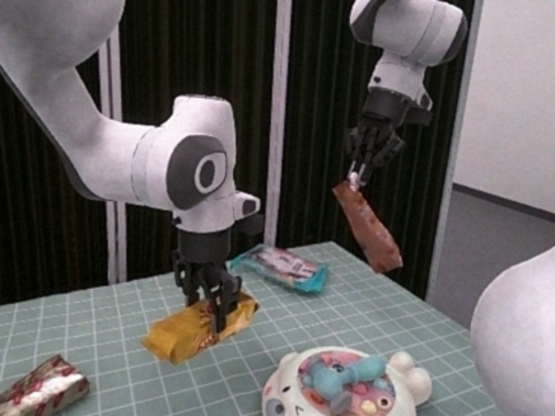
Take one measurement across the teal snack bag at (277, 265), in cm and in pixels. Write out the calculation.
Real size ≈ 20.8 cm
Opposite edges: (240, 255), (323, 278)
Size in pixels = sqrt((323 - 240)^2 + (278 - 255)^2) = 86 px
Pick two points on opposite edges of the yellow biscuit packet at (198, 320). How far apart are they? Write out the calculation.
Real size ≈ 6.7 cm
Opposite edges: (191, 305), (211, 345)
Size in pixels = sqrt((211 - 191)^2 + (345 - 305)^2) = 45 px
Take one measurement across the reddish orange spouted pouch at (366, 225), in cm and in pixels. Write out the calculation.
Real size ≈ 18.5 cm
Opposite edges: (343, 182), (391, 269)
Size in pixels = sqrt((391 - 343)^2 + (269 - 182)^2) = 99 px
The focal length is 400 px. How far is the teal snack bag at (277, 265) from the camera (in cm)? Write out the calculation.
Distance = focal length * real size / size in pixels = 400 * 20.8 / 86 = 96.7 cm
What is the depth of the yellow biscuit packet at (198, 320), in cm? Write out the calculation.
Distance = focal length * real size / size in pixels = 400 * 6.7 / 45 = 59.6 cm
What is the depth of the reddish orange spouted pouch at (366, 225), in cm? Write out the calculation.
Distance = focal length * real size / size in pixels = 400 * 18.5 / 99 = 74.7 cm
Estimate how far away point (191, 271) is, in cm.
59.0
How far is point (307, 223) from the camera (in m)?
1.313
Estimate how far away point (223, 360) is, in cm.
69.1
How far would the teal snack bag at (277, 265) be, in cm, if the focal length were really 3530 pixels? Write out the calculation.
Distance = focal length * real size / size in pixels = 3530 * 20.8 / 86 = 853.8 cm
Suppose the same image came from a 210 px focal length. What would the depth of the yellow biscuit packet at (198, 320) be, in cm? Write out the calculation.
Distance = focal length * real size / size in pixels = 210 * 6.7 / 45 = 31.3 cm
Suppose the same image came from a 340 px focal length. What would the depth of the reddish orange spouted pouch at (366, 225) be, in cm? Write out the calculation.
Distance = focal length * real size / size in pixels = 340 * 18.5 / 99 = 63.5 cm
